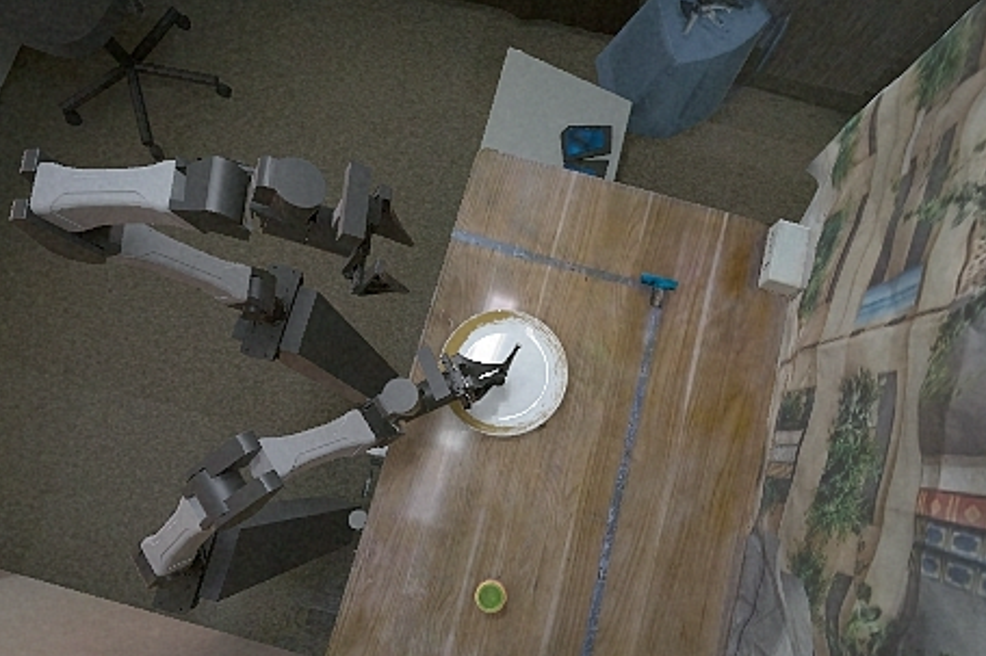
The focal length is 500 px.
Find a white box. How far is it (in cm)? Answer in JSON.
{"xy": [789, 263], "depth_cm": 103.8}
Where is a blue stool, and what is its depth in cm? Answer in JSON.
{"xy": [657, 53], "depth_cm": 176.3}
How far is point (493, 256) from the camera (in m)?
1.07
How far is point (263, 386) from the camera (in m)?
1.87
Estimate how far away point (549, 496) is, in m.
0.99
